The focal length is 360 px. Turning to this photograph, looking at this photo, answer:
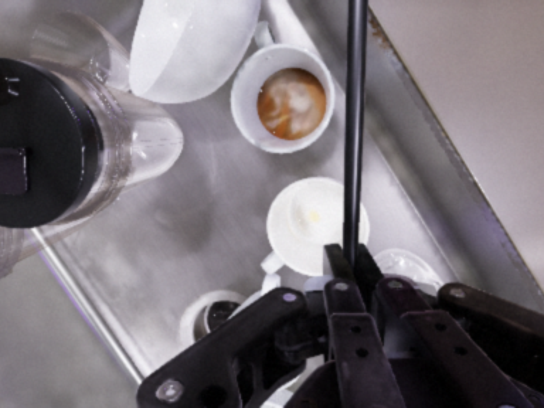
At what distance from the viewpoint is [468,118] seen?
7.10 inches

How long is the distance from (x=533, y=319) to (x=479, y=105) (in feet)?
0.381

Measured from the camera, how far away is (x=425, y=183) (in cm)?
32.4

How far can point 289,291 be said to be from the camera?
0.394 feet

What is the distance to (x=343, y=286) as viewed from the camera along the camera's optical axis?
0.397ft

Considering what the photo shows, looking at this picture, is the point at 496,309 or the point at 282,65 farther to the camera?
the point at 282,65

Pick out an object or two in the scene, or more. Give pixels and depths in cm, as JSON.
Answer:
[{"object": "white cup", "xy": [288, 97], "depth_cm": 35.7}, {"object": "utensil", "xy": [353, 84], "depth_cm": 13.3}]

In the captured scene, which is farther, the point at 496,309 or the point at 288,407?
the point at 496,309

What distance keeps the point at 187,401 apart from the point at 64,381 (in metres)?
0.381

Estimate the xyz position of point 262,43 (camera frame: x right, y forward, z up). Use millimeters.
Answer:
(-7, 306, 135)

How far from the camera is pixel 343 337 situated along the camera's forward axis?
0.089 m

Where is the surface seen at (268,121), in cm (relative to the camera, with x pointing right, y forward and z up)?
(-0.3, 36.5, 8.3)

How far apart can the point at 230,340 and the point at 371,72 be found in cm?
24.5

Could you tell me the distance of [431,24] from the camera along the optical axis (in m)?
0.177

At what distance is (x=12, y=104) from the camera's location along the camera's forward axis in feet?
0.648

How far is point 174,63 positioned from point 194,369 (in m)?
0.224

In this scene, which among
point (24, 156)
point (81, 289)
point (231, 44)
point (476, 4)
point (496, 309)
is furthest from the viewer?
point (81, 289)

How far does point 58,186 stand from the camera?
0.672 feet
